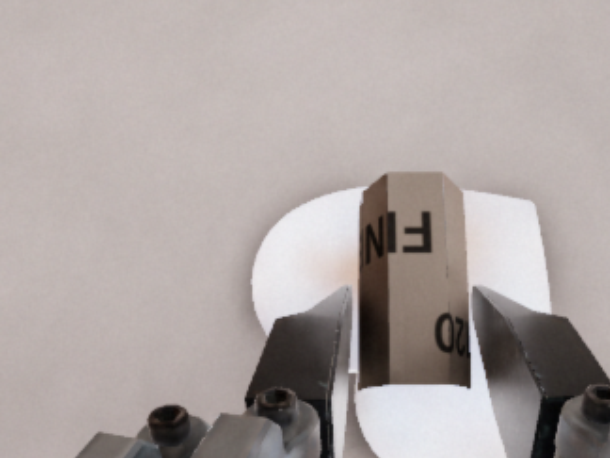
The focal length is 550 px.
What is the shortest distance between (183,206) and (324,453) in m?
0.112

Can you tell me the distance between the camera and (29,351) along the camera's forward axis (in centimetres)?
16.1

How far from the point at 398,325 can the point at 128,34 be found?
159 mm

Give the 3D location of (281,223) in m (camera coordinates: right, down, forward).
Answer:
(-0.007, -0.002, 0.153)

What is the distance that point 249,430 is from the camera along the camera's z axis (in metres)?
0.051

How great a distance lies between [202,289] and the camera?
0.160 meters

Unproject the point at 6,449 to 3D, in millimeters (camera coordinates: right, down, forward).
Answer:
(-99, 67, 151)

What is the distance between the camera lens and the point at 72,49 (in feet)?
0.660

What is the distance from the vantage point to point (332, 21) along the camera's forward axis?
187 mm

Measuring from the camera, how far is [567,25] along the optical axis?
0.176 meters

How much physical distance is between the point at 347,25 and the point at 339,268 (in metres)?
0.091

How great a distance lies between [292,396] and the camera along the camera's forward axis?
63 millimetres

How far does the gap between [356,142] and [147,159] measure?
0.224 feet

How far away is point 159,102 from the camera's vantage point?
0.185 metres

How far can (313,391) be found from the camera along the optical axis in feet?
0.237

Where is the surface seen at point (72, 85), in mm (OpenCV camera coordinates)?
(-88, -57, 194)
